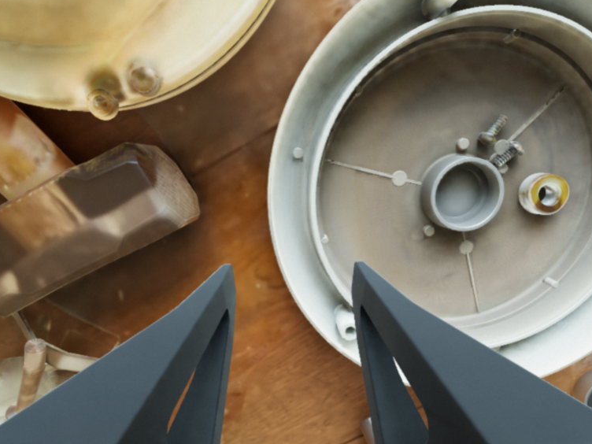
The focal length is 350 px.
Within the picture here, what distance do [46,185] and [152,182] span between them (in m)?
0.04

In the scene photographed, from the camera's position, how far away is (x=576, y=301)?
6.86 inches

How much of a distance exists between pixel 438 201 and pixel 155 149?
0.475 feet

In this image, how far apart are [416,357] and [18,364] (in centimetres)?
23.1

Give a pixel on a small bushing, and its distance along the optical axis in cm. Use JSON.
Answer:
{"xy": [554, 191], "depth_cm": 18.2}

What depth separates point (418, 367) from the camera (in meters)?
0.06

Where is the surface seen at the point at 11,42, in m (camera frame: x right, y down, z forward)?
(-0.098, -0.061, 0.125)

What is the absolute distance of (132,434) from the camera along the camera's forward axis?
0.05 metres

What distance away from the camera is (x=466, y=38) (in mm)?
171

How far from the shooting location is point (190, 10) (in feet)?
0.41

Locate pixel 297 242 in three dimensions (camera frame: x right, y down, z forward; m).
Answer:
(0.001, 0.011, 0.177)

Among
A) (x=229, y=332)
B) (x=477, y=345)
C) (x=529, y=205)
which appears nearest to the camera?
(x=477, y=345)

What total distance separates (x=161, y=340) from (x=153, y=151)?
0.380ft

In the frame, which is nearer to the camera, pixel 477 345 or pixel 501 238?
pixel 477 345

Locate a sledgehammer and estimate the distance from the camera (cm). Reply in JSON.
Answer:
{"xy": [98, 198], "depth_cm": 14.2}

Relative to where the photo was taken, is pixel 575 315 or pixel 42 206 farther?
pixel 575 315

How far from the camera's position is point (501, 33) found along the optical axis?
165 millimetres

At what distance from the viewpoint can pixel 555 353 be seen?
7.07 inches

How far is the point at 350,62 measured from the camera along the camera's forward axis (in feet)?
0.53
